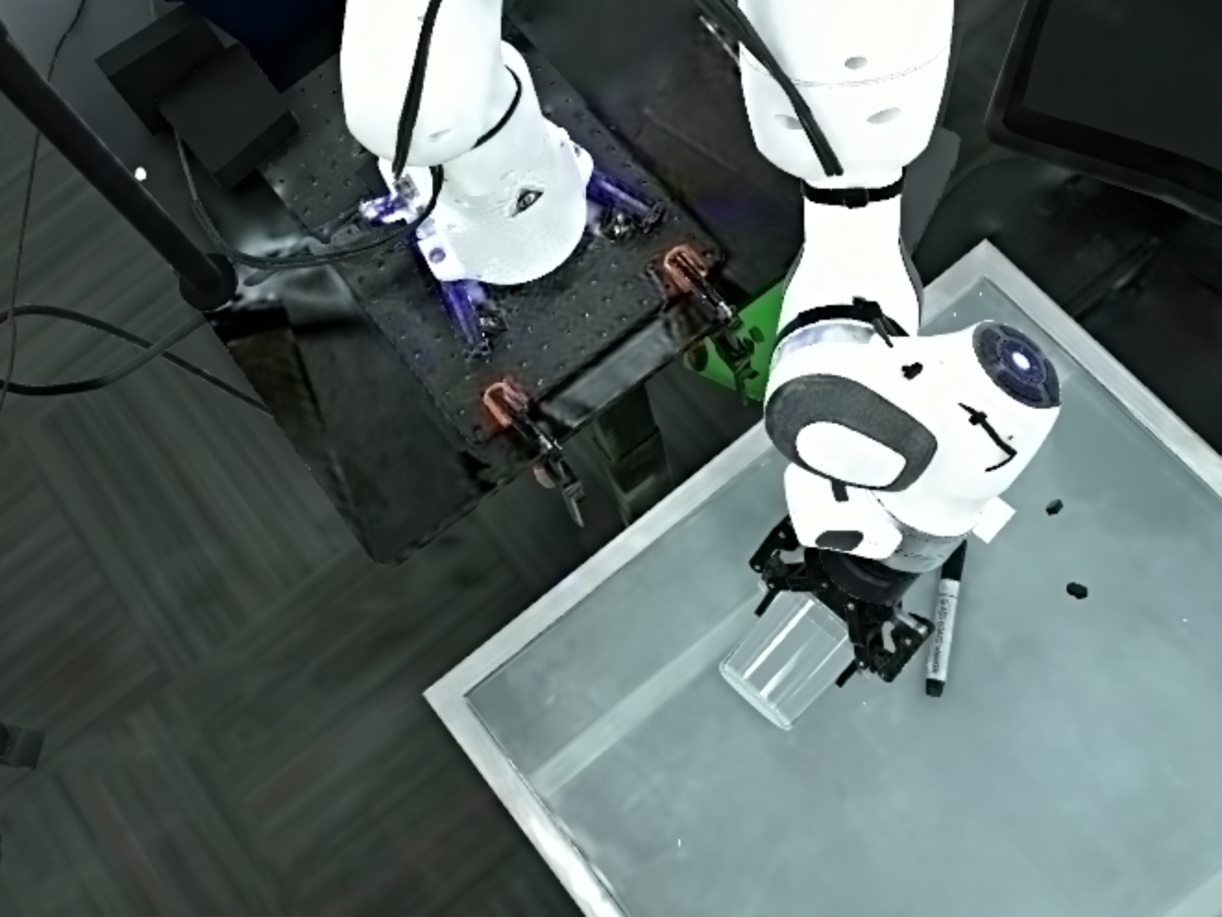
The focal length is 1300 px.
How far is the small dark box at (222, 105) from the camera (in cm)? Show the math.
True size ≈ 12.2 cm
Edge pixels: (194, 70), (265, 158)
Apparent size = sqrt((265 - 194)^2 + (158 - 70)^2) = 113 px
Distance from the camera = focal length * true size / apparent size = 1300 * 12.2 / 113 = 140.4 cm
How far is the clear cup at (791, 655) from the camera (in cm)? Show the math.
True size ≈ 9.7 cm
Edge pixels: (750, 703), (828, 613)
Apparent size = sqrt((828 - 750)^2 + (703 - 613)^2) = 119 px
Distance from the camera = focal length * true size / apparent size = 1300 * 9.7 / 119 = 106.0 cm
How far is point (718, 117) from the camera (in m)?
1.29
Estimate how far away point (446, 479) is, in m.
1.23
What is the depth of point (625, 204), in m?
1.24
